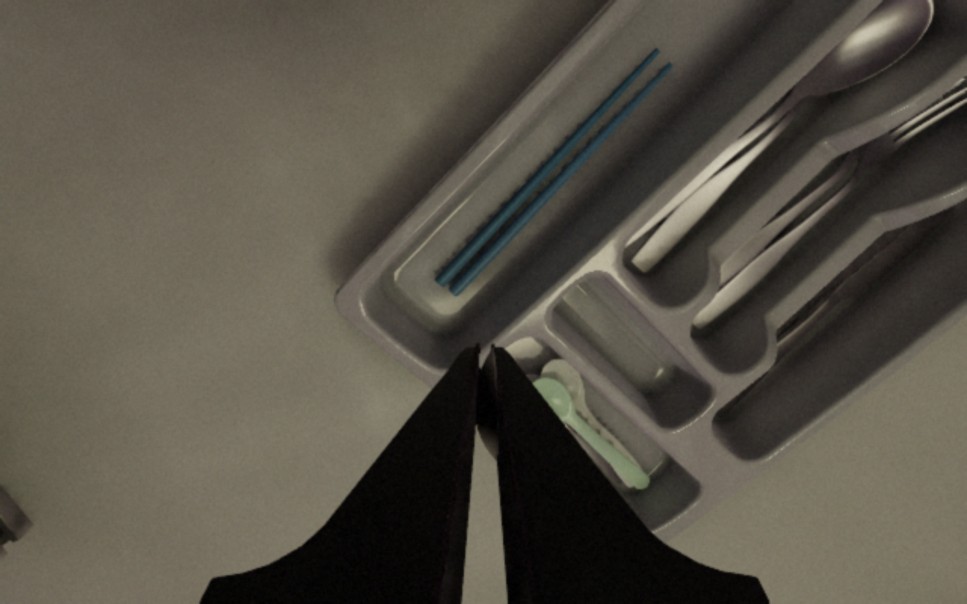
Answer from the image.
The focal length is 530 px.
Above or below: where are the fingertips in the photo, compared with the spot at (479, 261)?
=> Below
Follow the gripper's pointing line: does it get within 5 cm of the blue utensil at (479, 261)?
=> No
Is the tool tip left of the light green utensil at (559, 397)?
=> Yes
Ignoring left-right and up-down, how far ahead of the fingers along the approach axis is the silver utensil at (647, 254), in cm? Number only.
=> 18.4
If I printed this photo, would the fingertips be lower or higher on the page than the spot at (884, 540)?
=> Higher
